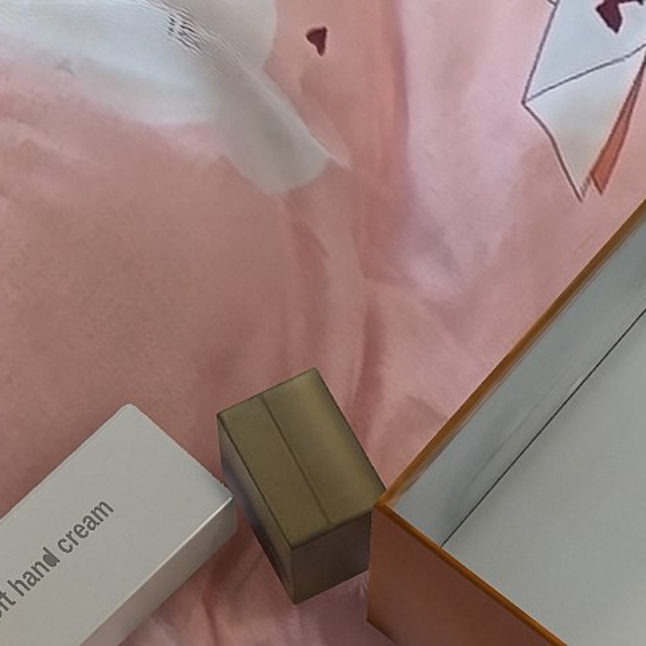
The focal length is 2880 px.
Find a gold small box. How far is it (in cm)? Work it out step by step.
Position in the image: (307, 464)
Endpoints: (255, 394), (355, 575)
Span in pixels = √((355 - 255)² + (575 - 394)²) = 207 px
Actual span ≈ 7.7 cm
Depth = focal length × actual span / span in pixels = 2880 × 7.7 / 207 = 107.1 cm
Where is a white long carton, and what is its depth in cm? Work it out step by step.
Position in the image: (116, 490)
Endpoints: (11, 510), (127, 636)
Span in pixels = √((127 - 11)² + (636 - 510)²) = 171 px
Actual span ≈ 6.1 cm
Depth = focal length × actual span / span in pixels = 2880 × 6.1 / 171 = 102.7 cm
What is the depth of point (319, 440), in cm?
100.1
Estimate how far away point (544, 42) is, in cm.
110.0
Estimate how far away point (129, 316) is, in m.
1.063
